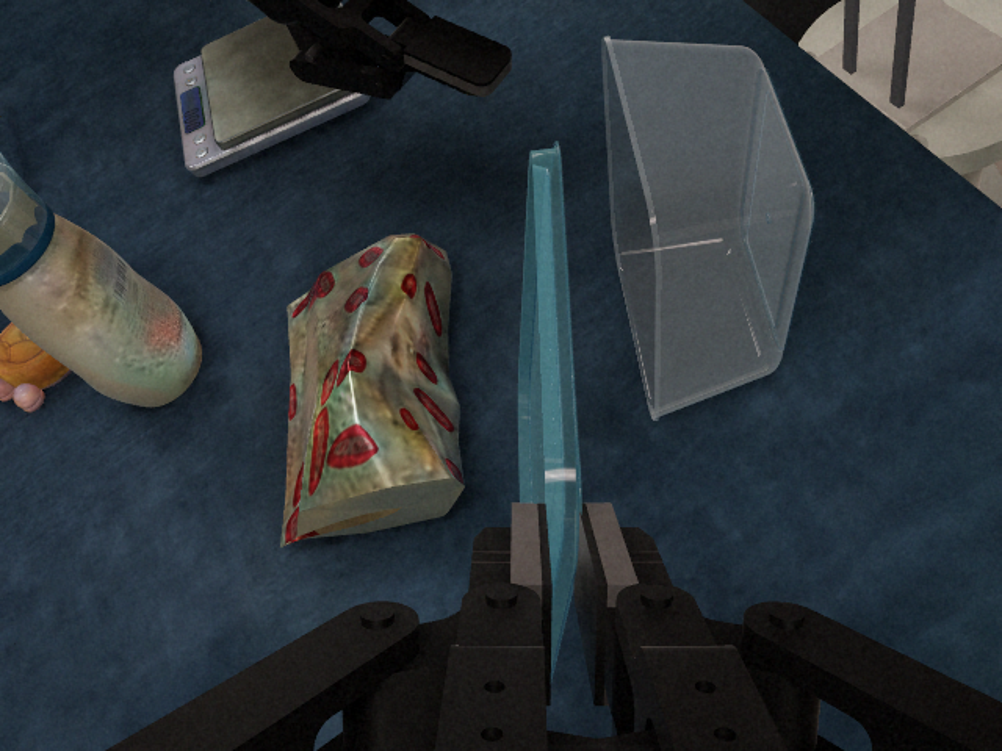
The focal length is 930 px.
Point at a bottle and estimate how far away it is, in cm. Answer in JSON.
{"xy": [86, 294], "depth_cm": 42.3}
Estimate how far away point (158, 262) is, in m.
0.550
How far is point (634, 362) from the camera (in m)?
0.426
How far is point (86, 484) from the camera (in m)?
0.483
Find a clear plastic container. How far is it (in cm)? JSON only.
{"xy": [717, 298], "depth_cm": 32.9}
